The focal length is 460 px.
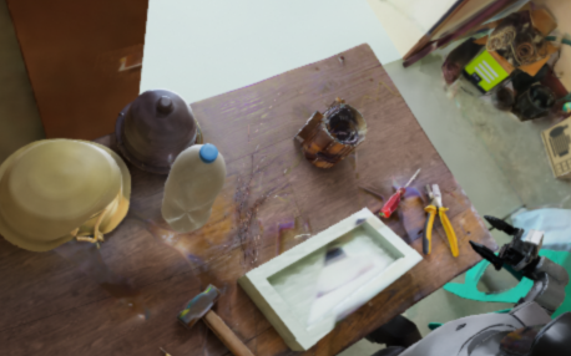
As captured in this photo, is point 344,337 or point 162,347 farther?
point 344,337

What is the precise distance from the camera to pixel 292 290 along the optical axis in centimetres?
101.3

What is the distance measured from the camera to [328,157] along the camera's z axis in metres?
1.131

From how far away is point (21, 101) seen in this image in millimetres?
1207

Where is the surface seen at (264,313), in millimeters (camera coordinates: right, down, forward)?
(-46, 298, 1004)

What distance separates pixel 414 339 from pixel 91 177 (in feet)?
2.977

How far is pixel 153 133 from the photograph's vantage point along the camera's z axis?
941 millimetres

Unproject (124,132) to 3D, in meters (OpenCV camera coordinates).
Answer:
(-0.360, -0.102, 1.001)

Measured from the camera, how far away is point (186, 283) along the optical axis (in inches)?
38.70

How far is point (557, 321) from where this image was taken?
0.685 m

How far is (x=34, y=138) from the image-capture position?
4.621ft

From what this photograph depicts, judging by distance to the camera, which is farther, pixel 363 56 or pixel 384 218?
pixel 363 56

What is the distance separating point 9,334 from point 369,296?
745 millimetres

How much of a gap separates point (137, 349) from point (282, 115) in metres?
0.674

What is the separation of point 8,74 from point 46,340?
0.654 metres

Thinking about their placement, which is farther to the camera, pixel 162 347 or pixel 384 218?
pixel 384 218

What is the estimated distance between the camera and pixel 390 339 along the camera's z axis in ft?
4.059
